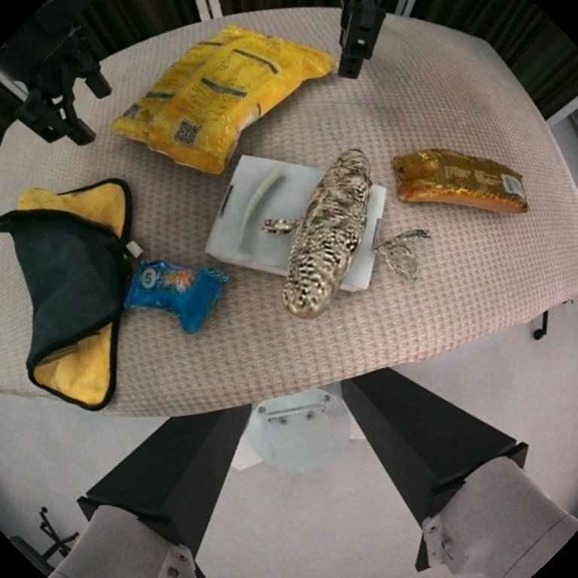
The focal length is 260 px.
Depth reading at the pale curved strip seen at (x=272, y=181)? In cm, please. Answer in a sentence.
The camera sees the pale curved strip seen at (x=272, y=181) at a depth of 19.4 cm.
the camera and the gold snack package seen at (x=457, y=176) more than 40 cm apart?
no
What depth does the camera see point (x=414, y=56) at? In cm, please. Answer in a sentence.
Point (x=414, y=56) has a depth from the camera of 26.1 cm.
